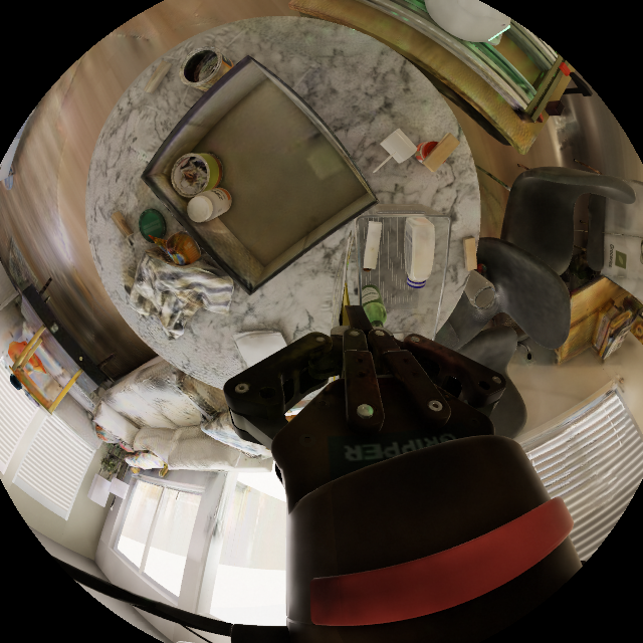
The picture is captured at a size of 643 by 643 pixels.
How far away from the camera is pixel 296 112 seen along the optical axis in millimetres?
325

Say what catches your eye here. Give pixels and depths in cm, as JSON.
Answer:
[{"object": "large shallow box", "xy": [255, 115], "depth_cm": 32.7}, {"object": "grey cylindrical container", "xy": [485, 294], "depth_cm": 75.7}, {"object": "striped cloth", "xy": [185, 293], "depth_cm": 52.3}, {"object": "chair", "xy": [543, 230], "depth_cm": 64.6}]

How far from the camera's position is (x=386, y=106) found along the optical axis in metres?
0.310

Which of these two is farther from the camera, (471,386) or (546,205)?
(546,205)

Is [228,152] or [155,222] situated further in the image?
[155,222]

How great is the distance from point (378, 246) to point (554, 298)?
0.586m

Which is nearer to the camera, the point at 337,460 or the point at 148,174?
the point at 337,460

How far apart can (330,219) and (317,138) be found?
6.28 inches

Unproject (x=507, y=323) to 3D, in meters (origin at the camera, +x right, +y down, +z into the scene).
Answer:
(1.353, 0.011, 1.436)

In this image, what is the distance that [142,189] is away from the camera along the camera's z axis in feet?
1.322

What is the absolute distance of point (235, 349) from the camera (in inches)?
26.40

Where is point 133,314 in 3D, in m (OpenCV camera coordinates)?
(-0.596, -0.021, 0.622)

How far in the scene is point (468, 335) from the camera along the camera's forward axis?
944 millimetres

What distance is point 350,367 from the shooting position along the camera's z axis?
9.2 centimetres

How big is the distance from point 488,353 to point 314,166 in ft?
3.690

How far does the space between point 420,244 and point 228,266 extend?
341 mm

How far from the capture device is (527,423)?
0.983m

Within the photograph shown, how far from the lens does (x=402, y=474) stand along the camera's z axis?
0.121 ft
